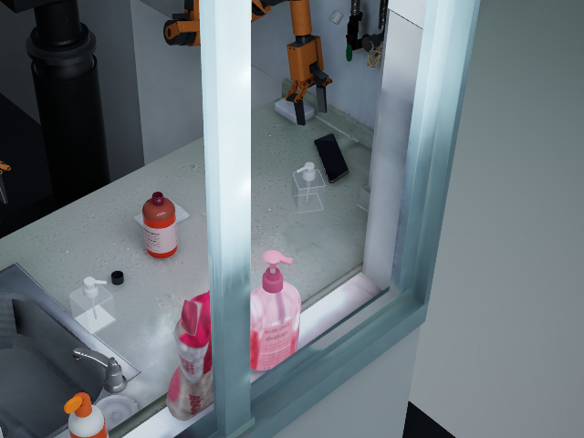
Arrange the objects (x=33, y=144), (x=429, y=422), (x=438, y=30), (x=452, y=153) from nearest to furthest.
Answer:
1. (x=438, y=30)
2. (x=452, y=153)
3. (x=429, y=422)
4. (x=33, y=144)

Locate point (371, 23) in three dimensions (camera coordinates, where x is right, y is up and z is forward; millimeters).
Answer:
(183, 449, 2255)

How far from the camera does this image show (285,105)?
2525 millimetres

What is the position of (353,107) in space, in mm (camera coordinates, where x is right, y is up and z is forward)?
(153, 277, 2435)

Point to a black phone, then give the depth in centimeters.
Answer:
(332,160), 237.4 centimeters

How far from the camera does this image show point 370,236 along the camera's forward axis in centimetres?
195.1

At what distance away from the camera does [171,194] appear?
7.479ft

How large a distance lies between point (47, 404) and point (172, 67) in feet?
4.132

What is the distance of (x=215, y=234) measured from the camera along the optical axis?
1332 millimetres

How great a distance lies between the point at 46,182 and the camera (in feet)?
11.790

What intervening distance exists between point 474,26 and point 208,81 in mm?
512

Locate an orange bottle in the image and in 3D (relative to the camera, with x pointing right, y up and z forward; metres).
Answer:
[156,213], at (-0.281, 0.012, 2.035)

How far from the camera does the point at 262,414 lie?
66.14 inches

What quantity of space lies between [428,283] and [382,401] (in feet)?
1.019

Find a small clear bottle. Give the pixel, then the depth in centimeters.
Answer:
(301,188), 219.5 centimeters

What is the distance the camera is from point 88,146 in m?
2.454

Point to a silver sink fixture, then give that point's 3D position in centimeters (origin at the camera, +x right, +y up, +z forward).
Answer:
[116,379], at (-32.6, -29.7, 182.4)

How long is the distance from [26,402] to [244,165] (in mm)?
980

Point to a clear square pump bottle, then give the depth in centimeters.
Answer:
(84,308), 190.0 centimeters

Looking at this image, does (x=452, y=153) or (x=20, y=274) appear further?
(x=20, y=274)

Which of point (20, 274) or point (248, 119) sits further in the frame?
point (20, 274)

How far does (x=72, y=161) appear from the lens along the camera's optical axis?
246.7 cm
